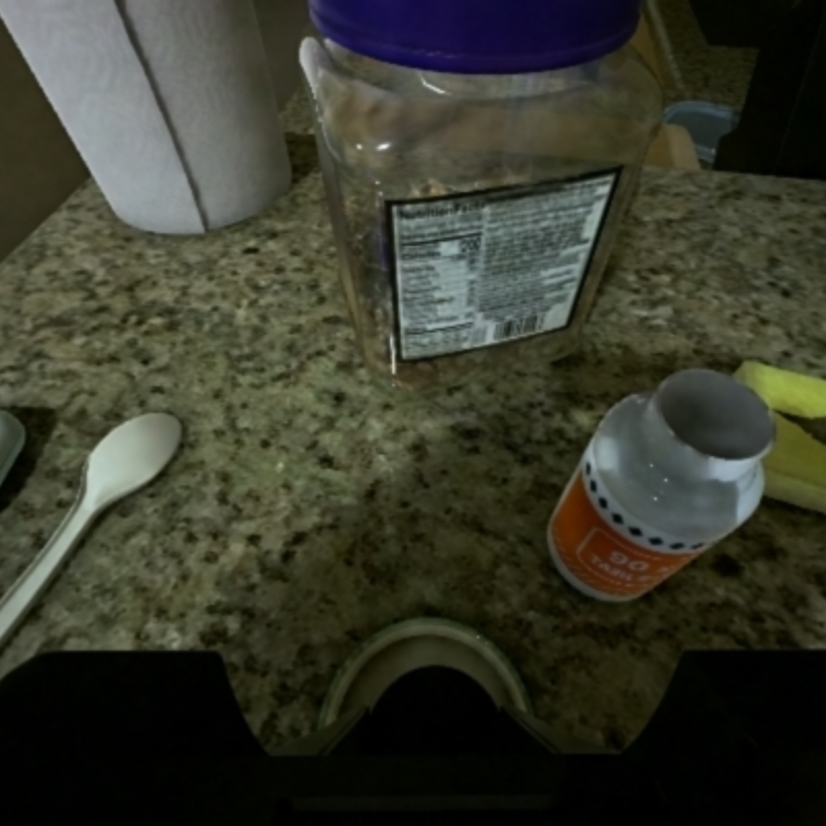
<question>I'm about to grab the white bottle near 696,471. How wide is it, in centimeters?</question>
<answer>4.9 cm</answer>
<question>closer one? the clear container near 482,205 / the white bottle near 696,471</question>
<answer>the white bottle</answer>
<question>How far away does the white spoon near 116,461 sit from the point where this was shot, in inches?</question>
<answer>8.7 in</answer>
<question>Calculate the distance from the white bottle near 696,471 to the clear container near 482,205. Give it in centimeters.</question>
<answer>11.4 cm</answer>
